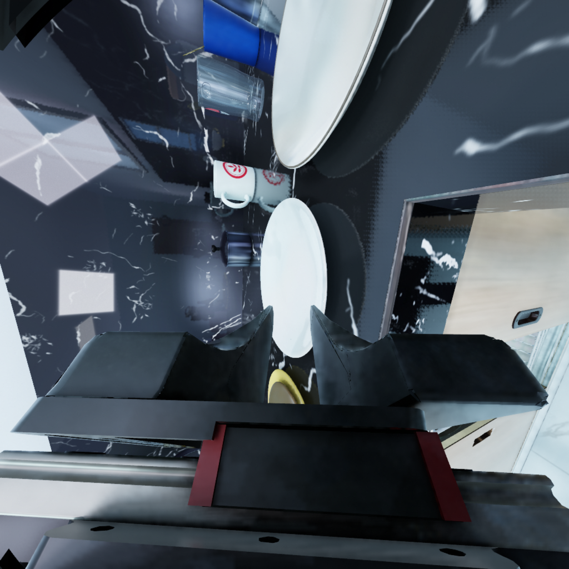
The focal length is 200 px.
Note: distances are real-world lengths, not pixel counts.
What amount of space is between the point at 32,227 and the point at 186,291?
385 mm

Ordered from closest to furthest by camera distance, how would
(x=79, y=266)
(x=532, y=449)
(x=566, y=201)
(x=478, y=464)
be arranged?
1. (x=566, y=201)
2. (x=478, y=464)
3. (x=79, y=266)
4. (x=532, y=449)

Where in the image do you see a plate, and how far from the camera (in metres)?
(322, 74), 0.230 metres

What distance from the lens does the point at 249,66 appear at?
53.5 centimetres

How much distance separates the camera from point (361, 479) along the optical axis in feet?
0.078

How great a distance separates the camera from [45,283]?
0.530 m

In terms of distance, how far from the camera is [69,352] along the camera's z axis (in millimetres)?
586

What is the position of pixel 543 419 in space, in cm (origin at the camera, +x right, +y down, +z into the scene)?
(81.2, 42.5, 62.0)

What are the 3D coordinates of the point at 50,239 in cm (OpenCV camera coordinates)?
(-60.8, -11.8, 51.4)

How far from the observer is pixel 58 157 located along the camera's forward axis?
0.485 m

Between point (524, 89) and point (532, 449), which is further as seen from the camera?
point (532, 449)

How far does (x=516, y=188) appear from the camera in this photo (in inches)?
4.08

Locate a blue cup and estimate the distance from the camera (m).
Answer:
(239,37), 0.435 m

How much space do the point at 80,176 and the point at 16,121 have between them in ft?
0.453

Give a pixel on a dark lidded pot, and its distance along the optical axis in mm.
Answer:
(243, 248), 569 mm

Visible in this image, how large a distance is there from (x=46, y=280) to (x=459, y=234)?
87.5cm

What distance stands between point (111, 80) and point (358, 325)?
79.6 cm

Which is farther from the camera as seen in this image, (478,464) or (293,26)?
(478,464)

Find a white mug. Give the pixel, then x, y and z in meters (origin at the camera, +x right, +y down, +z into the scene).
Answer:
(226, 176), at (-0.145, -0.270, 0.493)

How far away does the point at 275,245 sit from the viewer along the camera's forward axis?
369 millimetres

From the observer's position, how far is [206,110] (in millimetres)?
574

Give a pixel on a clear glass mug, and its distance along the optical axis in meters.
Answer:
[234,85], 0.404 meters
